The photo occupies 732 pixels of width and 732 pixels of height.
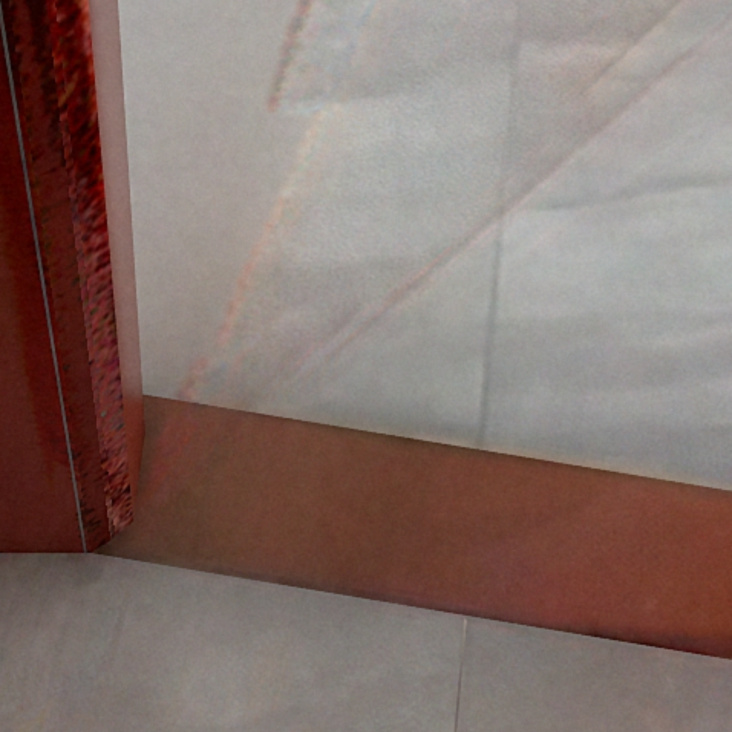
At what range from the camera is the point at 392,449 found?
3.661 feet

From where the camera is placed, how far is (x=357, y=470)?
1101 millimetres

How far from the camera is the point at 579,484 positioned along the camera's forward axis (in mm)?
1115

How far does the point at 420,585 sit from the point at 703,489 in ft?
0.831

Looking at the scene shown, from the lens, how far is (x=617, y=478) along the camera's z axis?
3.681ft

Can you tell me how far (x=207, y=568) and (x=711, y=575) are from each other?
15.46 inches

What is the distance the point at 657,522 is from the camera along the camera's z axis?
1.102m

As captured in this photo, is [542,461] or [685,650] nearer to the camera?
[685,650]

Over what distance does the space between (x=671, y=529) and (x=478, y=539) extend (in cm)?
15.7

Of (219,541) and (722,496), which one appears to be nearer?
(219,541)

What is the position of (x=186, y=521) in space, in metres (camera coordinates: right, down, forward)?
(-0.140, 0.121, 1.060)

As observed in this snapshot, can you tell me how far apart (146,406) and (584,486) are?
1.186ft

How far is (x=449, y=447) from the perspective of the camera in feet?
3.681

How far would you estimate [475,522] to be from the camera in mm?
1085

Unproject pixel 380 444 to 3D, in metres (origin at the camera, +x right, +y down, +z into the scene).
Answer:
(0.012, 0.064, 1.117)

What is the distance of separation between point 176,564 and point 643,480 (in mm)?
384

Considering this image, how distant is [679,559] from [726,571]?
3.8cm

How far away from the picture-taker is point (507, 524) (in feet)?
3.567

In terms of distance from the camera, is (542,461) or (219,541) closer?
(219,541)

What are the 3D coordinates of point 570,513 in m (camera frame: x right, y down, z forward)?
(0.163, 0.118, 1.099)

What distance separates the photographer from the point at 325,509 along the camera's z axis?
1.078 meters
